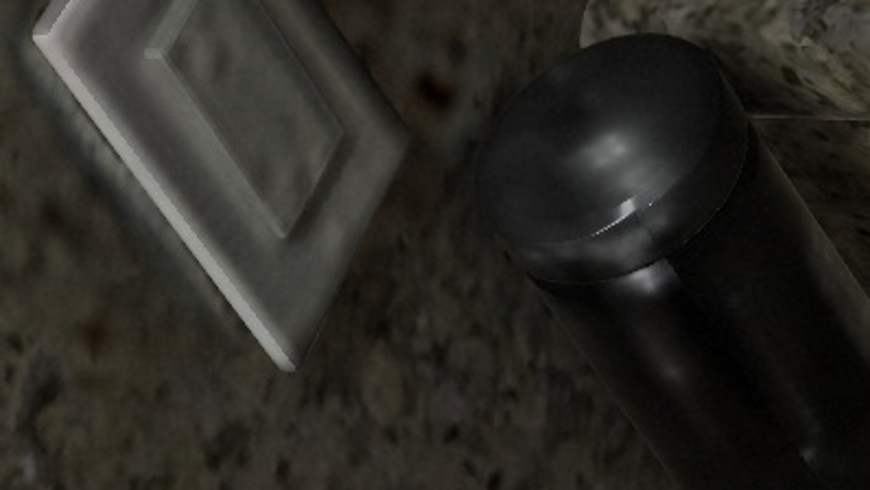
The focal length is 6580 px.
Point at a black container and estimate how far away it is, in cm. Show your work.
Pixel: (794, 370)
Edges: (597, 371), (819, 223)
Apparent size = √((819 − 597)² + (371 − 223)²) = 267 px
True size ≈ 6.5 cm
Distance = focal length × true size / apparent size = 6580 × 6.5 / 267 = 160.2 cm
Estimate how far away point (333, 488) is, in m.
1.56
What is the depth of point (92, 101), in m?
1.47
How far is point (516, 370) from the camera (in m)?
1.61
